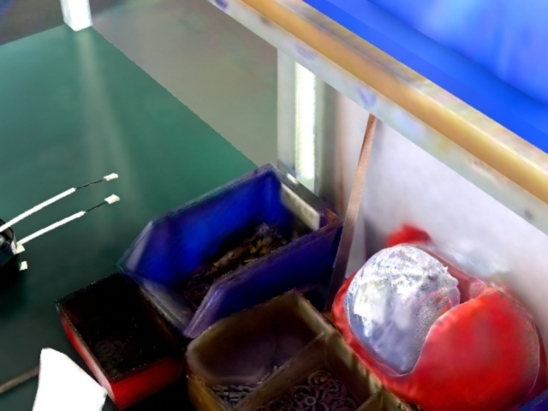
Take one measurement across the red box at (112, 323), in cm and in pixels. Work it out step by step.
Actual span ≈ 13.5 cm
Edge pixels: (86, 286), (159, 389)
Apparent span = sqrt((159 - 86)^2 + (389 - 286)^2) = 126 px
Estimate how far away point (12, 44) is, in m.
1.429
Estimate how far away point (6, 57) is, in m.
1.402
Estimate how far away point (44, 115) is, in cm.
129.4
